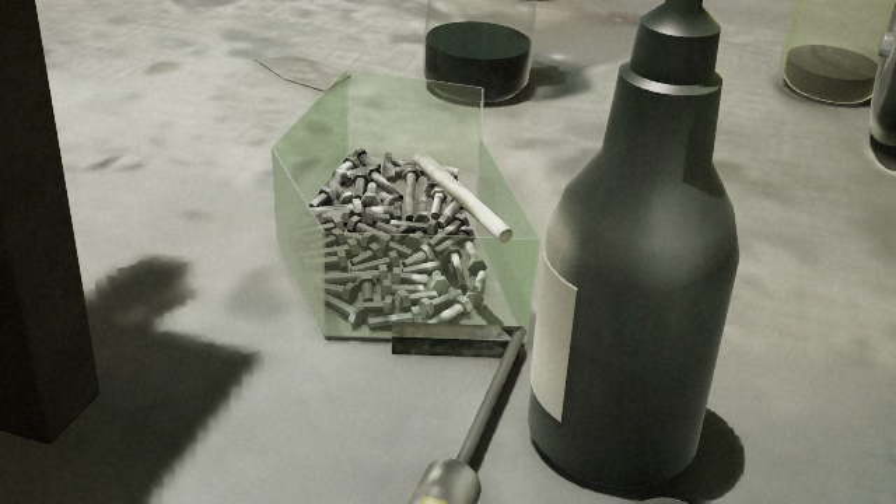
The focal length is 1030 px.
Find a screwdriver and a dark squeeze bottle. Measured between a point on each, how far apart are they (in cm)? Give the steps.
Screwdriver: pixel (445, 472), depth: about 37.3 cm
Dark squeeze bottle: pixel (647, 333), depth: about 35.7 cm
Offset in the image plane: about 8.7 cm
Depth offset = 37.3 - 35.7 = 1.6 cm
Distance = sqrt(offset in the image plane^2 + depth offset^2) = sqrt(8.7^2 + 1.6^2) = 8.8 cm
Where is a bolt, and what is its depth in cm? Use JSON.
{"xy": [412, 178], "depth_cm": 58.6}
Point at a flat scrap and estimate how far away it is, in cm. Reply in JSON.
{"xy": [324, 74], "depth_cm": 72.3}
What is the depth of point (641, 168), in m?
0.342
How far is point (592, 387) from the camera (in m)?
0.375
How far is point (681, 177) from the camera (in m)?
0.342
